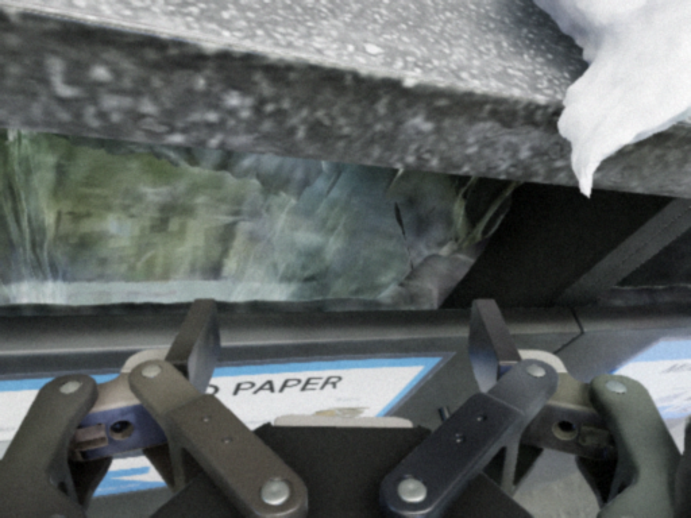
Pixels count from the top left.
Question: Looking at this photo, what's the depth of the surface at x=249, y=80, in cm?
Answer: 14.1

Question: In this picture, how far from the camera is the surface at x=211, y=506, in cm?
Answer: 11.3

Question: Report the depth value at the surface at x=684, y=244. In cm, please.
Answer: 70.6

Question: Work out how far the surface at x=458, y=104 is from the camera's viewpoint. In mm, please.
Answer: 164

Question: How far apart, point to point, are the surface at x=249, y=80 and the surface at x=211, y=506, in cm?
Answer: 9.7

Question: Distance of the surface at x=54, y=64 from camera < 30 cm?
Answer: yes

